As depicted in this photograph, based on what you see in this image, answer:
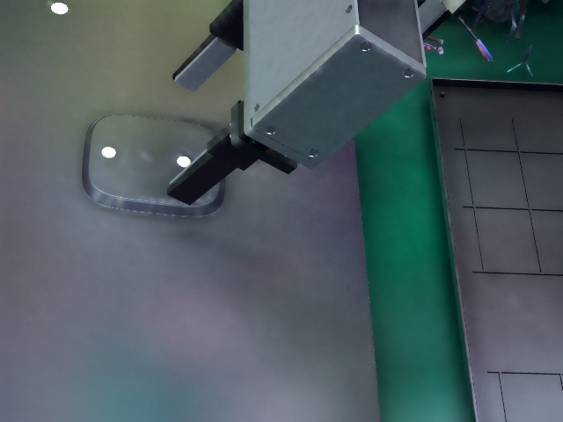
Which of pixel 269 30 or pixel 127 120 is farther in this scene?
pixel 127 120

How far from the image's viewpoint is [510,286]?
2.345ft

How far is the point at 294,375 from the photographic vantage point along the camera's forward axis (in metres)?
0.640

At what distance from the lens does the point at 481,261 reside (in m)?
0.724

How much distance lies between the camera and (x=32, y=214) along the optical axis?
2.200 feet

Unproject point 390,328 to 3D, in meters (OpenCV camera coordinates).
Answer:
(0.063, 0.068, 0.699)

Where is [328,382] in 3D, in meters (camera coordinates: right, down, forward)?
(0.025, 0.091, 0.642)

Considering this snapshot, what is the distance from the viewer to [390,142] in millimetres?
787

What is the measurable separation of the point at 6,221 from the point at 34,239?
0.019 metres

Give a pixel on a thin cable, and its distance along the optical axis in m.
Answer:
[482, 47], 0.831 m

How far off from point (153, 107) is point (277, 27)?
0.163 metres

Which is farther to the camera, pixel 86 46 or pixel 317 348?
pixel 86 46

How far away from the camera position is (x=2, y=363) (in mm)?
607

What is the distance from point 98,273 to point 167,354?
0.201 feet

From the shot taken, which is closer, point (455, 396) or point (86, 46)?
point (455, 396)

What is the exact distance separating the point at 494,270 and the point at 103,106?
255 mm

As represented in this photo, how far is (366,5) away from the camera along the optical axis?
1.823ft

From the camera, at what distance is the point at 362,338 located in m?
0.665
